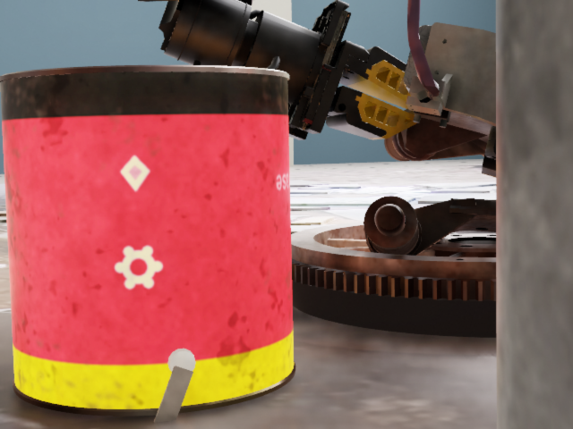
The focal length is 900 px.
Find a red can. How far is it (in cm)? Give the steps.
Pixel: (182, 325)
Endpoints: (144, 65), (151, 415)
Span in pixels = √((151 - 144)² + (415 - 65)²) = 350 px
Physical span ≈ 16.1 cm
Depth = focal length · physical span / span in pixels = 900 · 16.1 / 350 = 41.4 cm
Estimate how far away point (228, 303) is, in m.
0.427
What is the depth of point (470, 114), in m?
0.537
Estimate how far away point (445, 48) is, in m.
0.546
